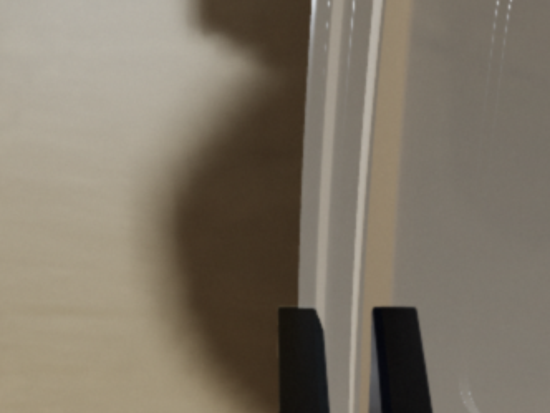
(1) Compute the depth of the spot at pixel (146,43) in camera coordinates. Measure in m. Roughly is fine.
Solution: About 0.21 meters.
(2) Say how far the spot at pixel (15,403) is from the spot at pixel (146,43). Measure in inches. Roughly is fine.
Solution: 4 inches or so.
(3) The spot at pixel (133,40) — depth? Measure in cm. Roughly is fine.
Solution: Depth: 21 centimeters.
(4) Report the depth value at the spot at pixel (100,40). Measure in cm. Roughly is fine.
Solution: Looks like 21 centimeters.
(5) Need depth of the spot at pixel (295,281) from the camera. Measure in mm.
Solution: About 239 millimeters from the camera.
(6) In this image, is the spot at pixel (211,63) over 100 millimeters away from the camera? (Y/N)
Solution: Y
